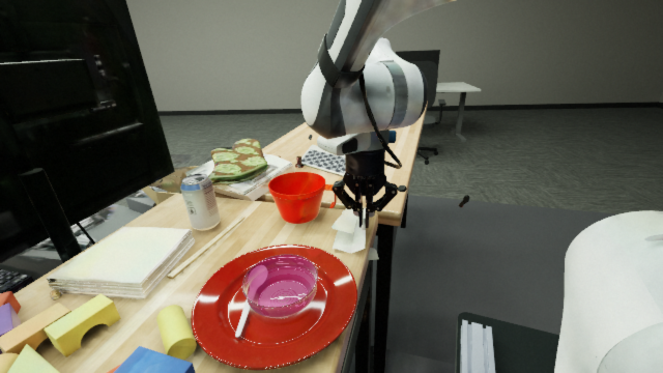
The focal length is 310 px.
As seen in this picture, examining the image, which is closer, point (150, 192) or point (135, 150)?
point (135, 150)

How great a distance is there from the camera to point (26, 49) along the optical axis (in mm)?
861

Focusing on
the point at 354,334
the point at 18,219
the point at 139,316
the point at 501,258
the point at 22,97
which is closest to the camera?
the point at 139,316

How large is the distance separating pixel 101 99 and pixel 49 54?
18.9 centimetres

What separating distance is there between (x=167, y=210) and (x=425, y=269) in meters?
1.662

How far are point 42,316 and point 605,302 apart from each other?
65.0 cm

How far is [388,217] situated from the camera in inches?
30.25

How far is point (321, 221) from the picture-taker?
2.398 ft

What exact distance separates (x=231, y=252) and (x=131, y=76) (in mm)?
986

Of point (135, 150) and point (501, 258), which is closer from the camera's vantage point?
point (135, 150)

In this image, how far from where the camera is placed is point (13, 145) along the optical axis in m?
0.797

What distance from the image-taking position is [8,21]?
2.690ft

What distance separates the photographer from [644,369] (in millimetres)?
139

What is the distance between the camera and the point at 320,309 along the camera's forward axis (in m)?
0.486

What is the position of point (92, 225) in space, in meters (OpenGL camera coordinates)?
(-1.311, -0.213, -1.690)

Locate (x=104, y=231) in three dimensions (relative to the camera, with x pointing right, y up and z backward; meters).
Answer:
(-1.225, -0.243, -1.659)

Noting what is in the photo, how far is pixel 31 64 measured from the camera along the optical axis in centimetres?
84.1
